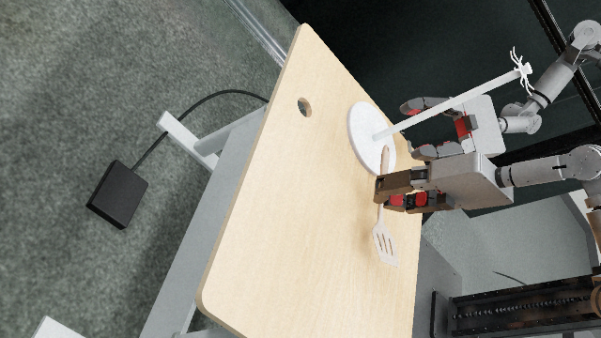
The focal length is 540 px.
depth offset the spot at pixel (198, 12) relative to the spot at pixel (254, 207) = 0.99 m
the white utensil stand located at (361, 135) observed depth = 1.36 m
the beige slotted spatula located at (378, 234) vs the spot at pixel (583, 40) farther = the spot at pixel (583, 40)
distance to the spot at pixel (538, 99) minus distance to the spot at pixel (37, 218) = 0.30 m
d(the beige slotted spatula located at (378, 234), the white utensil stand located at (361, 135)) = 0.28 m
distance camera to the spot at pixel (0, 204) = 1.25 m
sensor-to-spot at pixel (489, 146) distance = 1.48 m
